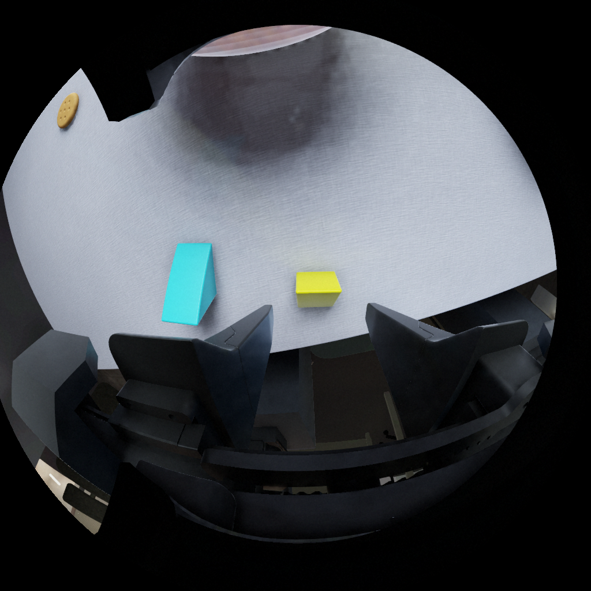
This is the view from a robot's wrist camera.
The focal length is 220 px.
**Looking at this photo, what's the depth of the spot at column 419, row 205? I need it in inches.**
4.9 inches

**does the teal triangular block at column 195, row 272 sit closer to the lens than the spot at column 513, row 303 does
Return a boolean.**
True

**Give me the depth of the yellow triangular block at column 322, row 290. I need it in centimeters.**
12.5 centimeters

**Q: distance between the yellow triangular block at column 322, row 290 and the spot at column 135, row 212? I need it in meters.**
0.152 meters

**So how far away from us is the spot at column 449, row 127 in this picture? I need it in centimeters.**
9.1 centimeters

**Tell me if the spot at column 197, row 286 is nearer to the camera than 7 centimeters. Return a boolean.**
False

